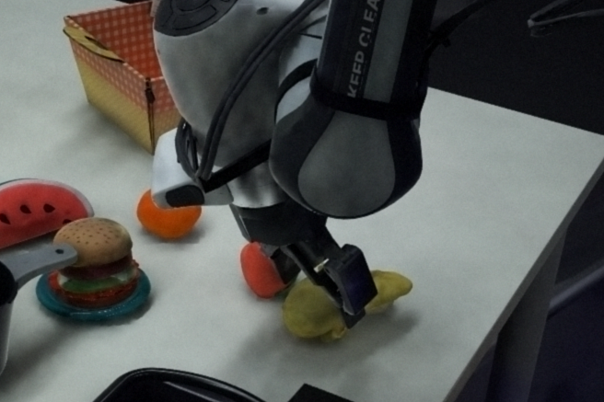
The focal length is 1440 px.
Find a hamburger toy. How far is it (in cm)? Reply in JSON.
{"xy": [102, 238], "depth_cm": 121.5}
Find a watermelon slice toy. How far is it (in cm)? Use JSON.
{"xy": [40, 207], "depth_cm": 132.2}
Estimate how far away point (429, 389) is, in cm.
118.7
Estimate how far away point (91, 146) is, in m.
1.501
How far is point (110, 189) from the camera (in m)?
1.429
